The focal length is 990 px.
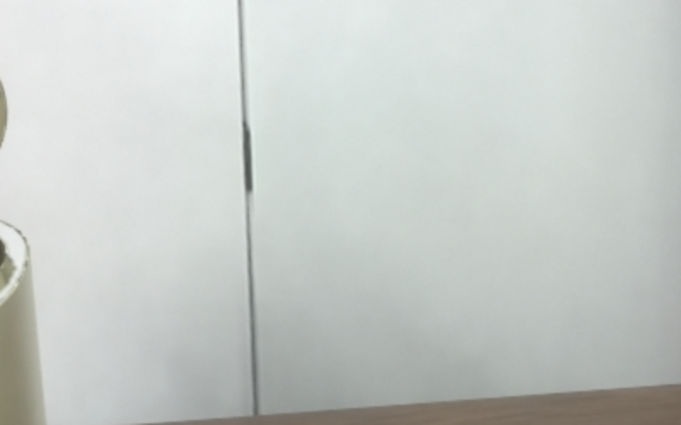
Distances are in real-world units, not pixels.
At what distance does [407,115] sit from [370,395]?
0.209 metres

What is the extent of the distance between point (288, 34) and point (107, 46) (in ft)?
0.415

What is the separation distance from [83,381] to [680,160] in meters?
0.478

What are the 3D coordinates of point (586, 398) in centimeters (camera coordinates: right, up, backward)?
(16.7, -12.7, -66.7)

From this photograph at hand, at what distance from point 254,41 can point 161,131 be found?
91mm

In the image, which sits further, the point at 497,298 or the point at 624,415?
the point at 497,298

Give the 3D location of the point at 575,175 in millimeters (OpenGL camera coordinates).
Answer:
(179, 28, -745)

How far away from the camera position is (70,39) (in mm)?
690

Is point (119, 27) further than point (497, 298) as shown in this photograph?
No

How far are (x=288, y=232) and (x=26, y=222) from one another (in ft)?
0.605

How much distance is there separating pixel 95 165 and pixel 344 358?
0.746 ft

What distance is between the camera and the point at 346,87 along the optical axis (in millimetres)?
710

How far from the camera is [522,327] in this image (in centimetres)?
75.2

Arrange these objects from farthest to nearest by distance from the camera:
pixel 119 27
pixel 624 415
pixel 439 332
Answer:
pixel 439 332 > pixel 119 27 > pixel 624 415

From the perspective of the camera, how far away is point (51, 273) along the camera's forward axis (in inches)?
27.81

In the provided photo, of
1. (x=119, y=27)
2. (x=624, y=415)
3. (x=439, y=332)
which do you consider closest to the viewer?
(x=624, y=415)

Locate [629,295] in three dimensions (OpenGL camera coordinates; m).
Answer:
(0.225, -0.065, -0.762)

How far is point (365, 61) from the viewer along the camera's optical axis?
0.710 m

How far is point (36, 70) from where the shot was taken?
69.0 cm

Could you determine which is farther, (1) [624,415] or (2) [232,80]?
(2) [232,80]

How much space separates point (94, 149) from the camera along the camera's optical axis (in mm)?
699

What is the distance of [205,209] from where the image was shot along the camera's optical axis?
707mm

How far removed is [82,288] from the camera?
709 mm
